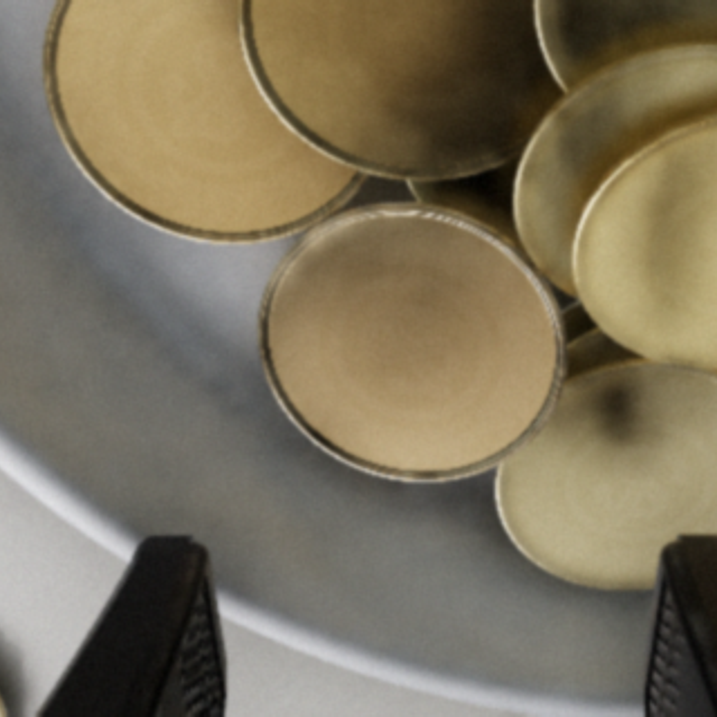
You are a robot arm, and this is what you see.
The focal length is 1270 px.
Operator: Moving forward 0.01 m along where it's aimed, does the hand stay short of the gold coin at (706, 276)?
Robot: Yes
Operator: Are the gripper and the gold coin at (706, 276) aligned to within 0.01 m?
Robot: No
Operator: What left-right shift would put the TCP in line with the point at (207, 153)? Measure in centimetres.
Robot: It comes to 2.3 cm to the left.
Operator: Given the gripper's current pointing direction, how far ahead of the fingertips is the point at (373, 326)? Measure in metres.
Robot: Looks like 0.024 m.
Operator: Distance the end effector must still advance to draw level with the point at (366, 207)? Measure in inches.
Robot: 1.0 in forward.
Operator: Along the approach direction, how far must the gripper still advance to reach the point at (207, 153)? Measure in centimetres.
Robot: Approximately 2.8 cm.
